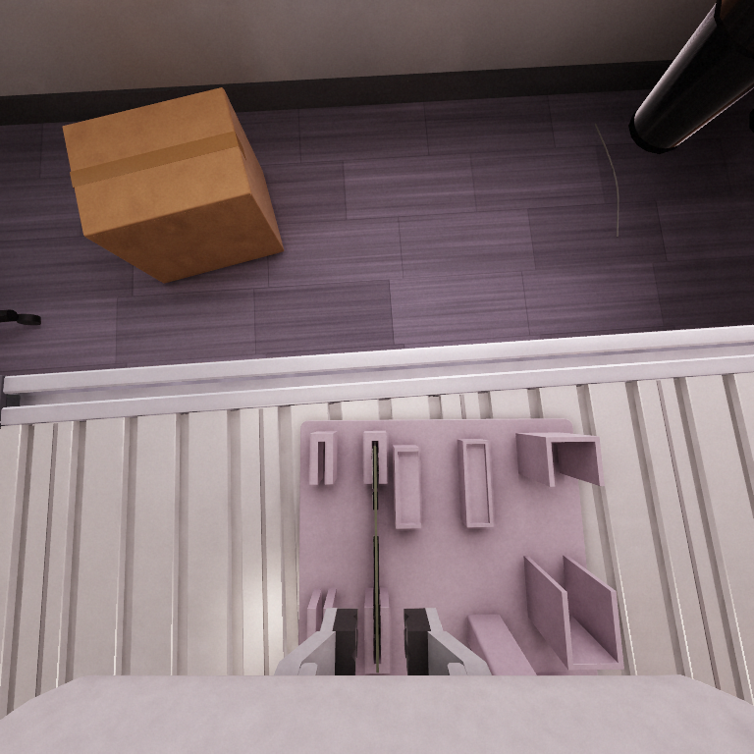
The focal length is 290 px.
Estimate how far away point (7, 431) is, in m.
0.23
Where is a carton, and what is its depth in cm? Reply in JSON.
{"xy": [138, 176], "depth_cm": 79.8}
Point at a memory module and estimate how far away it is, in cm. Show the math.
Location: (375, 544)
Endpoints: (374, 442), (377, 672)
Span in the image = sqrt((377 - 374)**2 + (672 - 442)**2) = 230 px
Actual span ~ 13.6 cm
Depth = focal length * actual span / span in the image = 290 * 13.6 / 230 = 17.1 cm
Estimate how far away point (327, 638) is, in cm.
11.3
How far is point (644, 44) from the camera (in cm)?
103.8
